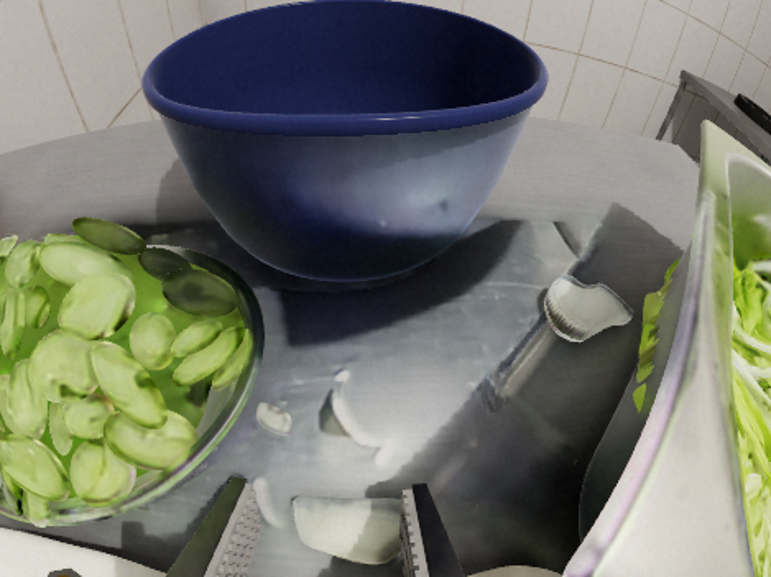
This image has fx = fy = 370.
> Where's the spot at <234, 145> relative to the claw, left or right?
Left for the spot at <234, 145>.
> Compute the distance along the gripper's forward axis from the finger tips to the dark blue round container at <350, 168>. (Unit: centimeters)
Roughly 1.6 centimeters.
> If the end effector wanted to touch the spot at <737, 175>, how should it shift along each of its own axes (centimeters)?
The fingertips will meet the spot at <737, 175> after a gripper-frame move of 22.5 centimeters to the right, 12.7 centimeters up and 3.6 centimeters forward.
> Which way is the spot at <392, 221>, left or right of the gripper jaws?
Looks like right.
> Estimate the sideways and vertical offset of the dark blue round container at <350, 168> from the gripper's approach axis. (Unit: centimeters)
To line the gripper up with the dark blue round container at <350, 168> in its own frame, it should move 0.7 centimeters to the right and 10.8 centimeters up.
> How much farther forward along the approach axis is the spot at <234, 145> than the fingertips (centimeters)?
I'd say 1.4 centimeters.
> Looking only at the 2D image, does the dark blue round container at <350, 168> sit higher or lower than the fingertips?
The dark blue round container at <350, 168> is higher in the 2D image.
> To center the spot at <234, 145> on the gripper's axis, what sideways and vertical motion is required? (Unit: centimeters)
To center the spot at <234, 145> on the tool axis, the gripper moves 2.9 centimeters to the left and 11.6 centimeters up.
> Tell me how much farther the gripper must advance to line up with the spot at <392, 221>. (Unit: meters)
0.038 meters ahead.
